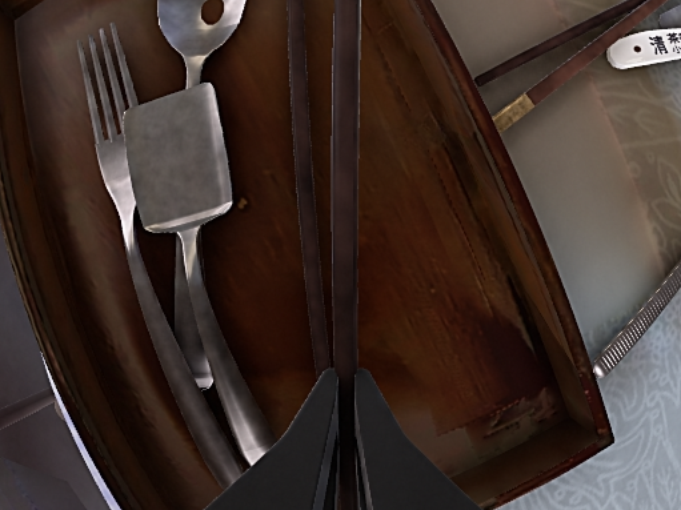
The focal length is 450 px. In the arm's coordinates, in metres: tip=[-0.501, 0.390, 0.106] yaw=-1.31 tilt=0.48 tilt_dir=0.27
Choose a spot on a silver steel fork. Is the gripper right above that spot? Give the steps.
Silver steel fork: at (205, 424)
Where the gripper would land: (348, 342)
Offset right in the picture ≈ -0.054 m
Offset up in the picture ≈ -0.032 m
Picture right, in the arm's axes = (cos(yaw), sin(yaw)) = (cos(-1.31), sin(-1.31)) = (0.258, -0.966)
Picture up, in the arm's axes = (-sin(yaw), cos(yaw)) = (0.966, 0.258)
Move = offset right × picture right + offset up × picture up = -0.054 × (0.258, -0.966) + (-0.032) × (0.966, 0.258) = (-0.045, 0.044) m
Target = tip + move = (-0.501, 0.390) + (-0.045, 0.044) = (-0.546, 0.434) m
Length of the move = √((-0.045)² + 0.044²) = 0.063 m
Lined up (within 0.02 m)? 0.063 ≥ 0.02, so no
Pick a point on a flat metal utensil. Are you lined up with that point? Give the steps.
Flat metal utensil: at (168, 128)
Where the gripper would land: (348, 342)
Offset right in the picture ≈ -0.067 m
Offset up in the picture ≈ 0.077 m
Picture right, in the arm's axes = (cos(yaw), sin(yaw)) = (cos(-1.31), sin(-1.31)) = (0.258, -0.966)
Picture up, in the arm's axes = (-sin(yaw), cos(yaw)) = (0.966, 0.258)
Move = offset right × picture right + offset up × picture up = -0.067 × (0.258, -0.966) + 0.077 × (0.966, 0.258) = (0.057, 0.085) m
Target = tip + move = (-0.501, 0.390) + (0.057, 0.085) = (-0.444, 0.475) m
Length of the move = √(0.057² + 0.085²) = 0.102 m
Lined up (within 0.02 m)? 0.102 ≥ 0.02, so no
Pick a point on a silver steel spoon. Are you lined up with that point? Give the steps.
Silver steel spoon: at (189, 35)
Where the gripper would land: (348, 342)
Offset right in the picture ≈ -0.067 m
Offset up in the picture ≈ 0.118 m
Picture right, in the arm's axes = (cos(yaw), sin(yaw)) = (cos(-1.31), sin(-1.31)) = (0.258, -0.966)
Picture up, in the arm's axes = (-sin(yaw), cos(yaw)) = (0.966, 0.258)
Move = offset right × picture right + offset up × picture up = -0.067 × (0.258, -0.966) + 0.118 × (0.966, 0.258) = (0.097, 0.095) m
Target = tip + move = (-0.501, 0.390) + (0.097, 0.095) = (-0.404, 0.485) m
Length of the move = √(0.097² + 0.095²) = 0.136 m
Lined up (within 0.02 m)? 0.136 ≥ 0.02, so no
